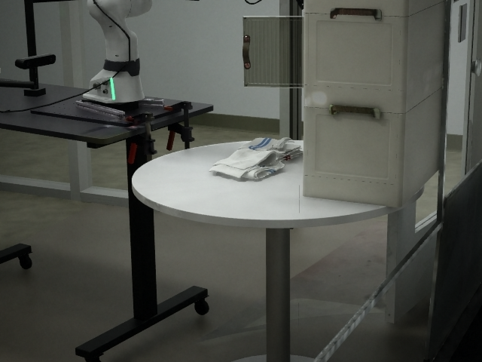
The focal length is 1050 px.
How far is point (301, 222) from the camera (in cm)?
286.0
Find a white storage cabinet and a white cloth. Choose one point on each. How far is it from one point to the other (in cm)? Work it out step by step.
White storage cabinet: pixel (392, 74), depth ≈ 285.5 cm
White cloth: pixel (239, 159), depth ≈ 335.1 cm
Difference in the image plane ≈ 47.0 cm
Depth difference = 335.1 - 285.5 = 49.6 cm
Total distance = √(difference in the image plane² + depth difference²) = √(47.0² + 49.6²) = 68.3 cm
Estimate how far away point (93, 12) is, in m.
3.505
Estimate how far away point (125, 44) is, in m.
3.580
